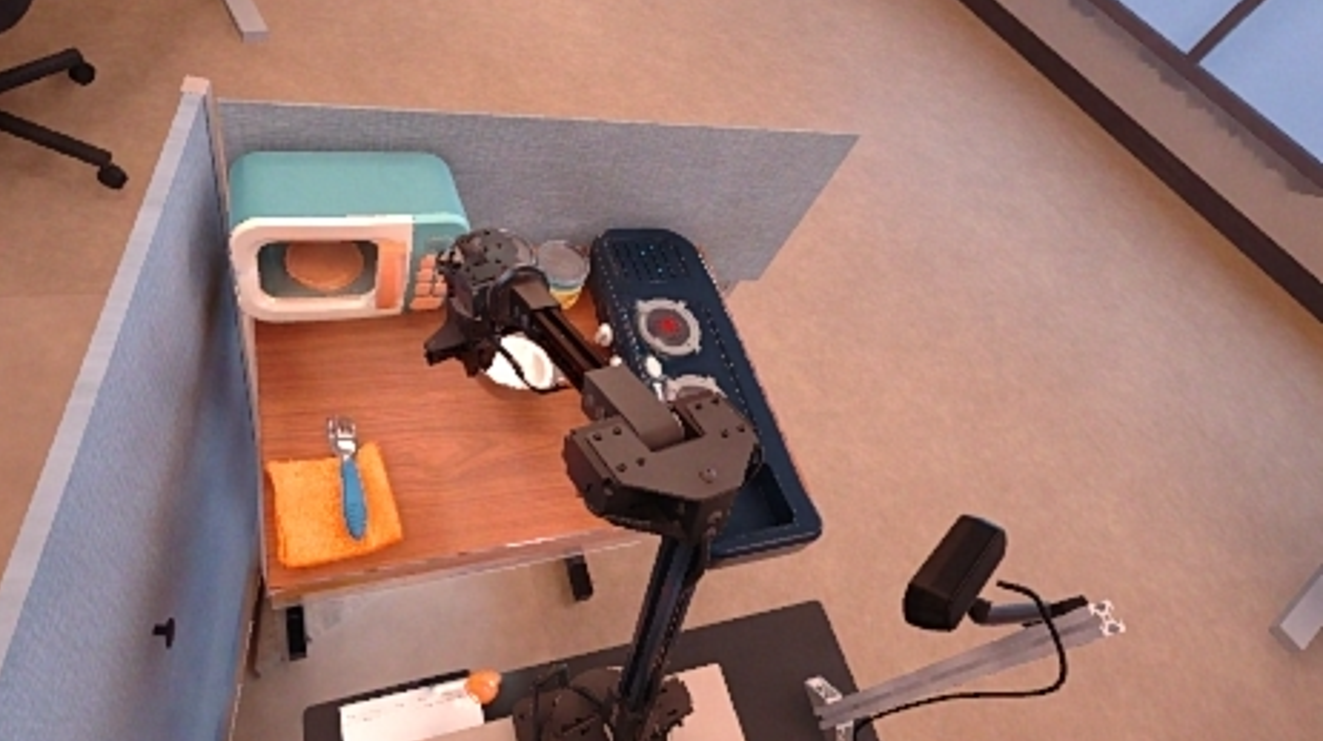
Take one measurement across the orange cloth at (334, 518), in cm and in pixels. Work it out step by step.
Actual size ≈ 10.4 cm
Endpoints: (322, 458), (343, 560)
Size in the image = √((343 − 322)² + (560 − 458)²) = 104 px
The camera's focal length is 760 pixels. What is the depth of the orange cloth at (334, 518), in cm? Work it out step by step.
Distance from the camera = focal length × actual size / size in the image = 760 × 10.4 / 104 = 76.0 cm
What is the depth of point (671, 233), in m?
1.013
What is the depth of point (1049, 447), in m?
2.111
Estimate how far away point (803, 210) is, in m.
1.097
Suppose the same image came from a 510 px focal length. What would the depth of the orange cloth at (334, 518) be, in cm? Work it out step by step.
Distance from the camera = focal length × actual size / size in the image = 510 × 10.4 / 104 = 51.0 cm
